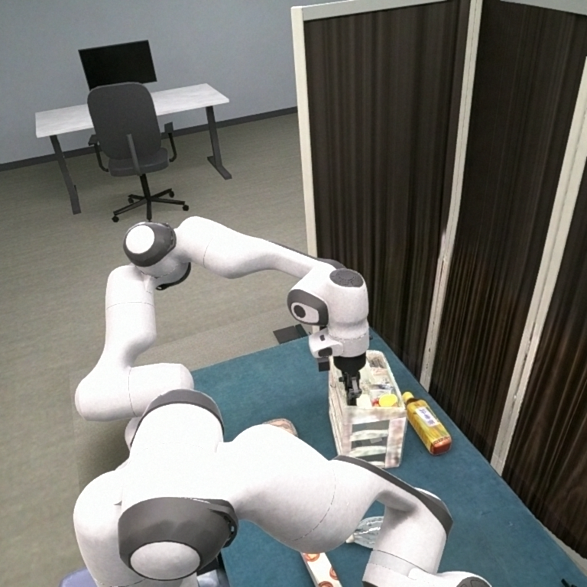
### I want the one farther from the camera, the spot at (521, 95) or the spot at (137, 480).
spot at (521, 95)

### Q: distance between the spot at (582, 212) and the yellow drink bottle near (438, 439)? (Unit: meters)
0.65

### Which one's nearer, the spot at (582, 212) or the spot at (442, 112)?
spot at (582, 212)

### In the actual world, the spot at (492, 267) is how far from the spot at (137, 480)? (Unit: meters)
1.33

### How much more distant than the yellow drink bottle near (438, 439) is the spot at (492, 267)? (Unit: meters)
0.24

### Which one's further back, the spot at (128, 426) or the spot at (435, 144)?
spot at (435, 144)

